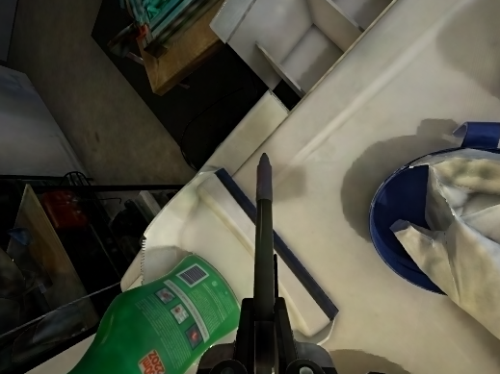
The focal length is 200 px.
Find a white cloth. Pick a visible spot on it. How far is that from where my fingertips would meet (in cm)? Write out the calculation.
Where the fingertips would meet: pixel (263, 314), depth ≈ 10.5 cm
White cloth: pixel (470, 253), depth ≈ 12.1 cm
Forward = object depth - fingertip depth = 12.1 - 10.5 = 1.6 cm
Right of the fingertips ≈ 12.3 cm
Down from the fingertips ≈ -2.8 cm
Straight-line distance = √(forward² + right² + down²) = √(1.6² + 12.3² + (-2.8)²) = 12.7 cm
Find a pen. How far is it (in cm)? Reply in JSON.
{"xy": [265, 325], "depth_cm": 8.7}
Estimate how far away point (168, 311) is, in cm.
21.6
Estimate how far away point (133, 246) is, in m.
1.06
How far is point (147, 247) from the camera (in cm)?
30.1
